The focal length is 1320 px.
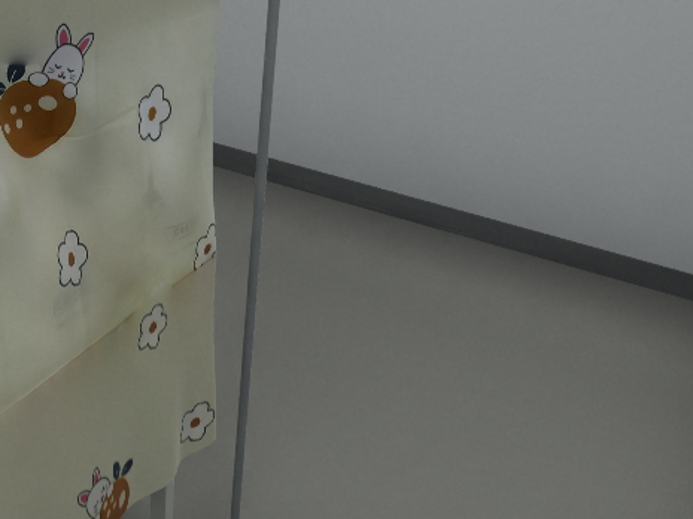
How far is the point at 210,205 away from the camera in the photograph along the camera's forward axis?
2.352 meters

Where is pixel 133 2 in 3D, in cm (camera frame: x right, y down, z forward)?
(-31.6, -37.9, 197.9)

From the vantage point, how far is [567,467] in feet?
10.484

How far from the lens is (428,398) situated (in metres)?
3.390

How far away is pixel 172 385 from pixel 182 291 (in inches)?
7.33

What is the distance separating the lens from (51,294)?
1.985 m

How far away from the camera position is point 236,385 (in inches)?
131.96

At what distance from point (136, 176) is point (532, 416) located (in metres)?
1.584

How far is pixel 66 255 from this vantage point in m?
2.013

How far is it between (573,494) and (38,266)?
63.88 inches

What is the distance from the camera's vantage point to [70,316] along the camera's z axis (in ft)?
6.718

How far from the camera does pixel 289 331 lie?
3.603m

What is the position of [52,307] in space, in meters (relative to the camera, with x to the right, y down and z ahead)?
(-0.447, 0.074, 1.998)

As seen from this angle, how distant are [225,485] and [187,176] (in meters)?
1.005

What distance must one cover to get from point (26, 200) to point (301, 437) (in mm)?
1423

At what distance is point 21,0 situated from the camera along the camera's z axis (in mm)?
1790

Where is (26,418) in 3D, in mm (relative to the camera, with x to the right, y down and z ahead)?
(-491, 243, 1996)
